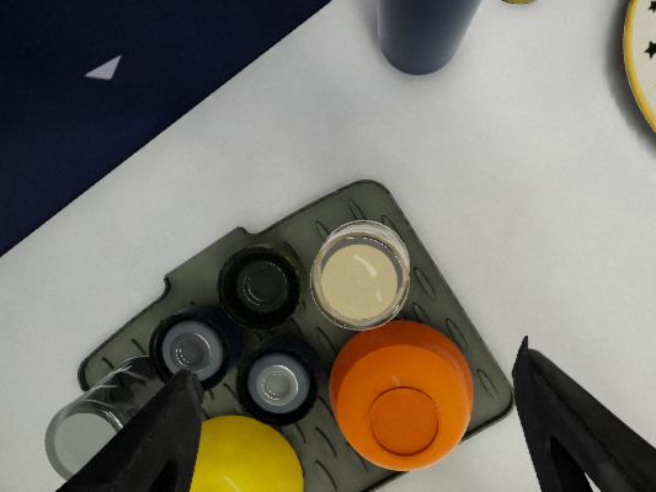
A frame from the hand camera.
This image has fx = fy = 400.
> depth from camera for the amber drinking glass at x=366, y=284
around 252 mm
> I want to know how far the navy lid at x=275, y=362 is from the olive lid at x=248, y=277.
around 69 mm
> Which has the larger distance to the camera, the spot at x=1, y=374 or the orange bowl at x=395, y=394?
the spot at x=1, y=374
> What is the distance between the spot at x=276, y=122 and the orange bowl at x=395, y=394, measured point to point?
around 229 mm
> Give me the depth of the navy lid at x=275, y=362.
around 312 mm
> Along the viewing direction, how far away is the olive lid at x=248, y=277?
around 318 mm
